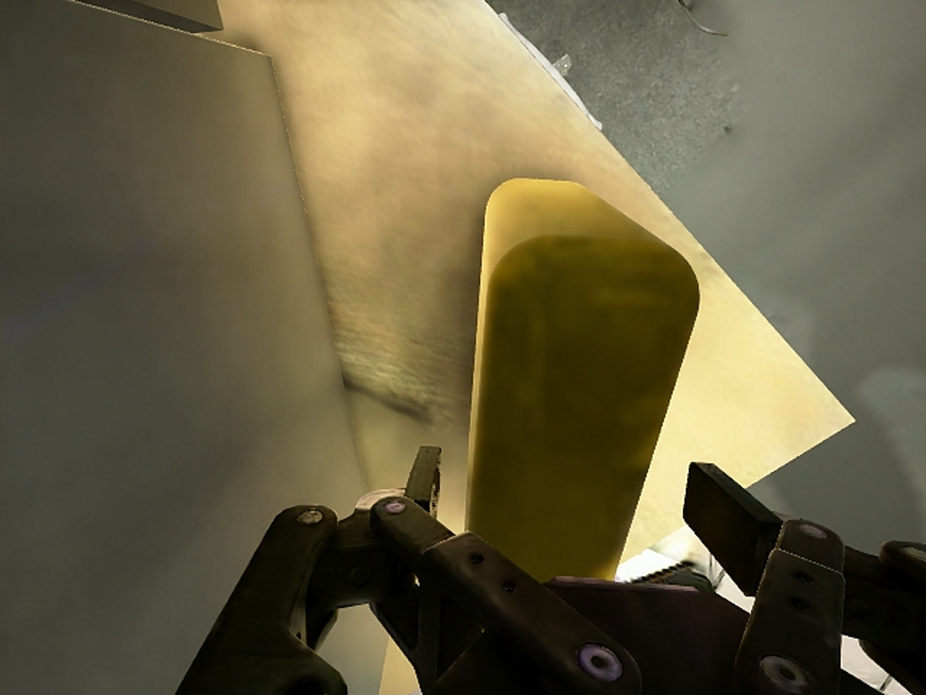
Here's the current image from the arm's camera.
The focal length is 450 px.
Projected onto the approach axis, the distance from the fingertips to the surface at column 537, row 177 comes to 11.0 centimetres.
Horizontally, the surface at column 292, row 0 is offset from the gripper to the left.
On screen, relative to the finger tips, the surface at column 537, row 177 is higher.
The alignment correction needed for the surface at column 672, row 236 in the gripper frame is 8.5 centimetres to the right and 8.8 centimetres up.
